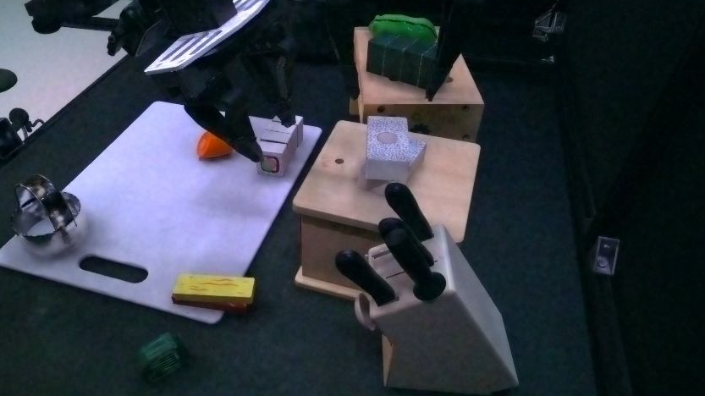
### In this picture, how far from the camera is the reddish brown slab at pixel (236, 307)? In inches, please. Answer in a sentence.
It's 19.0 inches away.

### Jaw opening for the shiny metal container at pixel (58, 209)? In inches, please. Tell me briefly.
Something like 2.9 inches.

### Along the viewing direction, how far away is the shiny metal container at pixel (58, 209)? In inches, please. Tell me briefly.
About 20.7 inches.

### Camera distance of the white board at pixel (159, 212)? In inches, please. Tell me briefly.
Depth: 23.6 inches.

